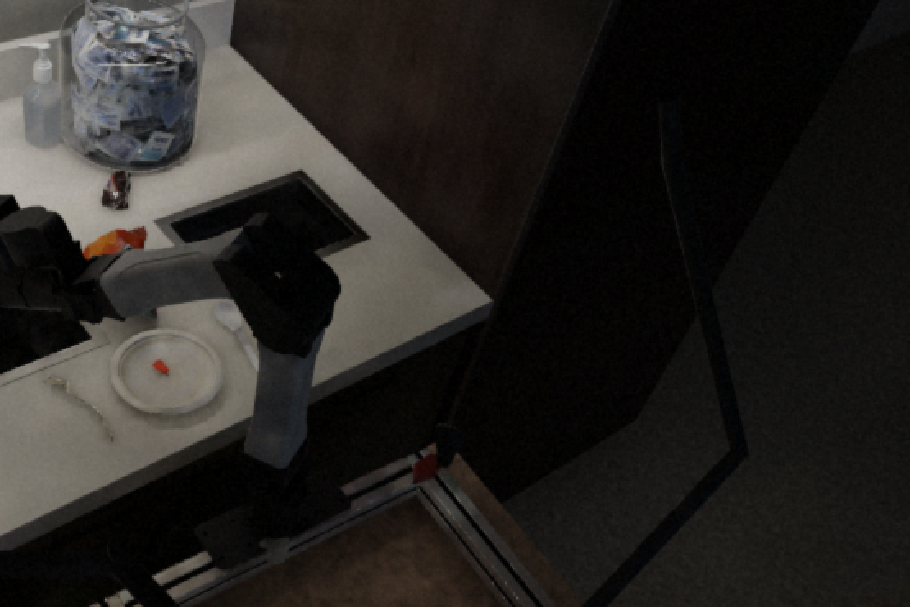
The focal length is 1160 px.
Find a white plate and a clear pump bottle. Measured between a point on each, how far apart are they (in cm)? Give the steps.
White plate: pixel (182, 351), depth ≈ 161.0 cm
Clear pump bottle: pixel (40, 95), depth ≈ 177.1 cm
Gap in the image plane ≈ 46.0 cm
Depth gap = 177.1 − 161.0 = 16.1 cm
Straight-line distance = √(gap in the image plane² + depth gap²) = √(46.0² + 16.1²) = 48.7 cm
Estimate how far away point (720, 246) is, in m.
2.44
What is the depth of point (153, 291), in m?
1.25
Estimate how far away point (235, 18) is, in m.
2.10
